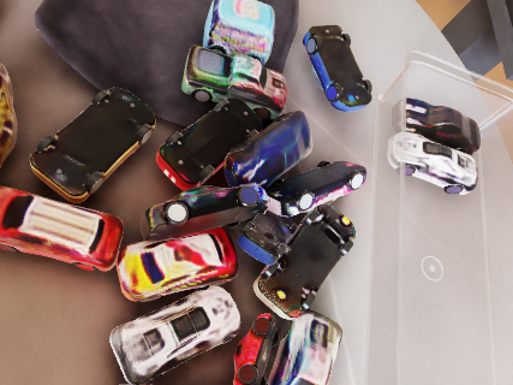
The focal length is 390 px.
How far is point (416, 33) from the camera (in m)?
0.33
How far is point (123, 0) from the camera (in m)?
0.25
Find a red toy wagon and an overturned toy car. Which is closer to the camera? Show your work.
Red toy wagon: pixel (51, 220), depth: about 18.0 cm
Overturned toy car: pixel (194, 143), depth: about 21.8 cm
Depths: 18.0 < 21.8
Answer: red toy wagon
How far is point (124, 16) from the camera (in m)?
0.25
